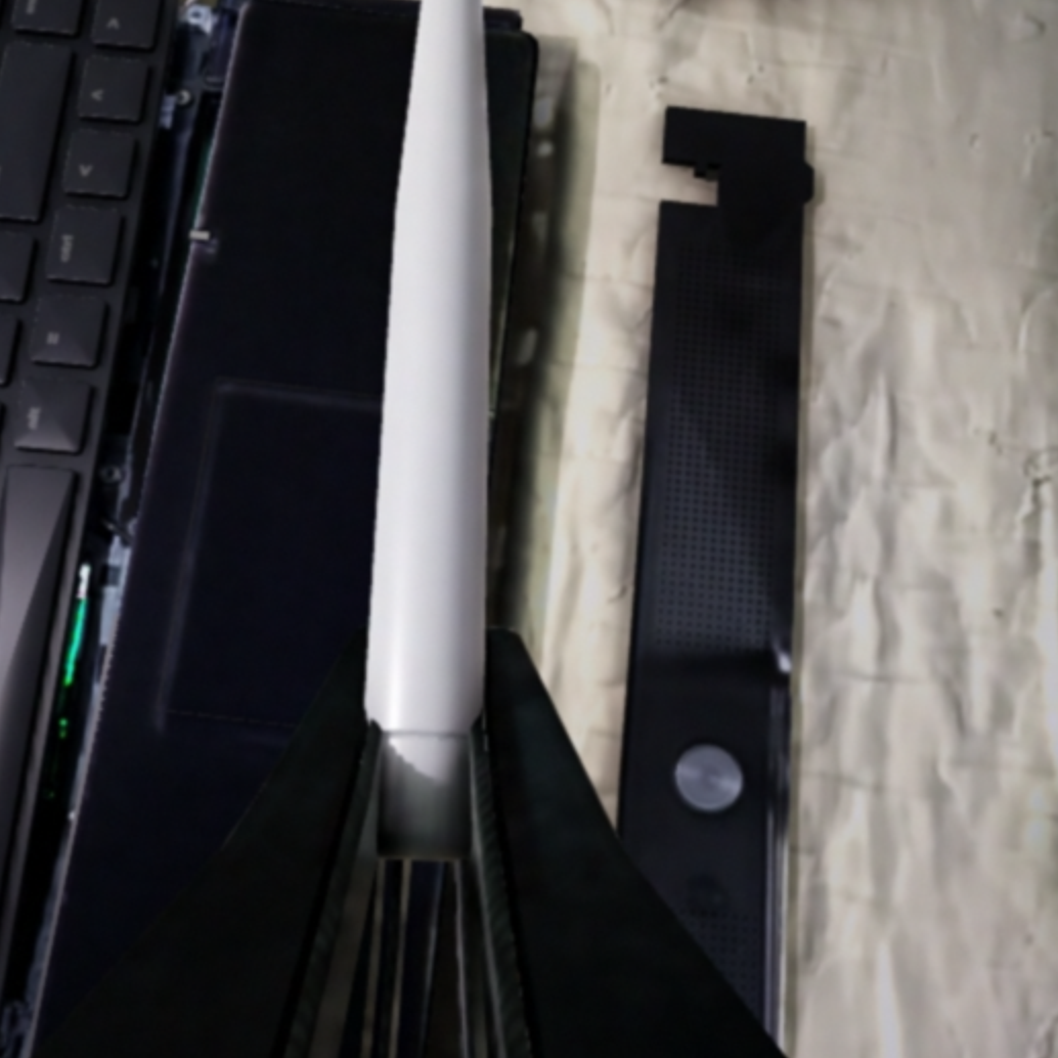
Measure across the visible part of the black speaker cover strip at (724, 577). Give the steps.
Actual span ≈ 3.8 cm
Opposite edges: (634, 574), (793, 580)
Span in pixels = √((793 − 634)² + (580 − 574)²) = 159 px
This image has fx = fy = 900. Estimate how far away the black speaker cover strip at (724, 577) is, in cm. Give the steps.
Depth = focal length × actual span ÷ span in pixels = 900 × 3.8 ÷ 159 = 21.5 cm
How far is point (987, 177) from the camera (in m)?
0.24
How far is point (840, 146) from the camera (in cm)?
24.4
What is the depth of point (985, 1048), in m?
0.20
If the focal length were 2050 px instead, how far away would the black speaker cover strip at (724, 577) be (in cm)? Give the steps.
Depth = focal length × actual span ÷ span in pixels = 2050 × 3.8 ÷ 159 = 49.0 cm
